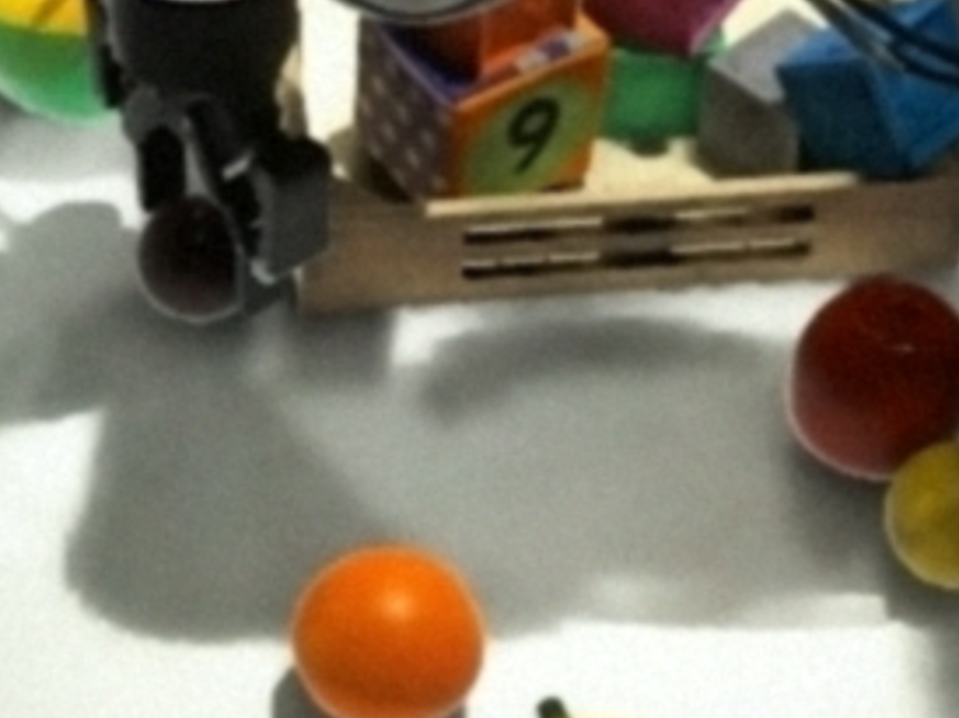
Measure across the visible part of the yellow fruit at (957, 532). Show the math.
Real size ~ 5.7 cm
Edge pixels: (957, 442), (957, 588)
Apparent size = 588 - 442 = 146 px
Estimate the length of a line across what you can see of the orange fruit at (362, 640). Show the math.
Real size ~ 7.2 cm
Edge pixels: (290, 640), (485, 640)
Apparent size = 485 - 290 = 195 px
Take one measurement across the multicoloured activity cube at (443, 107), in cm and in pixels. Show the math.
Real size ~ 10.9 cm
Edge pixels: (353, 109), (601, 105)
Apparent size = sqrt((601 - 353)**2 + (109 - 105)**2) = 248 px
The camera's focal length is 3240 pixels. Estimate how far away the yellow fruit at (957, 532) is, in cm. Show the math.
Depth = focal length * real size / apparent size = 3240 * 5.7 / 146 = 126.5 cm
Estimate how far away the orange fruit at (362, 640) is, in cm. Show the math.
Depth = focal length * real size / apparent size = 3240 * 7.2 / 195 = 119.6 cm
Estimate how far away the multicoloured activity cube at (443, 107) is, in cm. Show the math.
Depth = focal length * real size / apparent size = 3240 * 10.9 / 248 = 142.4 cm
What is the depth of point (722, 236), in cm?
136.2
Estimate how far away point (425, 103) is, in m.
1.361
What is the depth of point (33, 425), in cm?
134.9
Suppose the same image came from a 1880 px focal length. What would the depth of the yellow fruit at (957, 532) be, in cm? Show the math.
Depth = focal length * real size / apparent size = 1880 * 5.7 / 146 = 73.4 cm
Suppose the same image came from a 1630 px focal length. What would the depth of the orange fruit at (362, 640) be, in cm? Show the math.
Depth = focal length * real size / apparent size = 1630 * 7.2 / 195 = 60.2 cm
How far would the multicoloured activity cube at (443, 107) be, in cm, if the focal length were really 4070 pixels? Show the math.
Depth = focal length * real size / apparent size = 4070 * 10.9 / 248 = 178.9 cm
